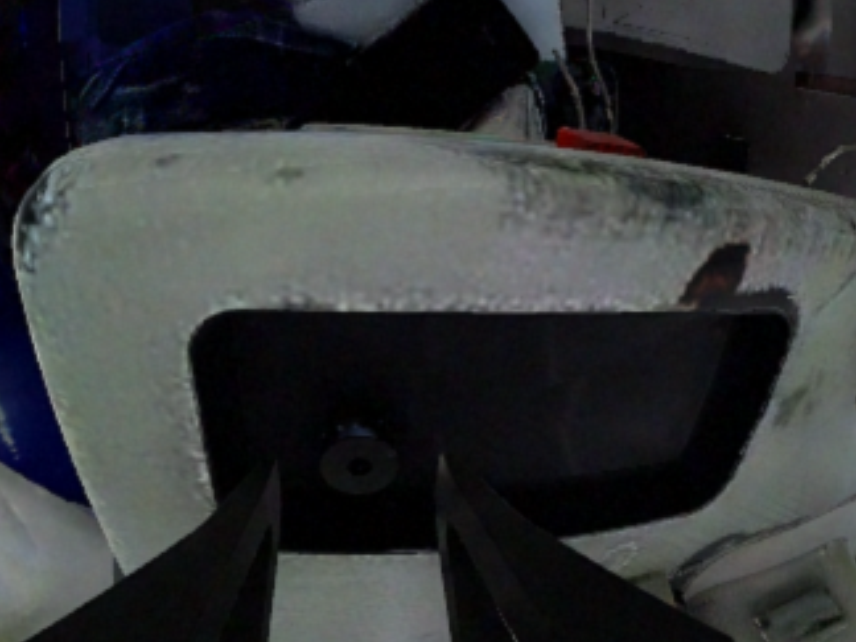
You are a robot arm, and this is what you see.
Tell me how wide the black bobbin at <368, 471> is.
0.016m
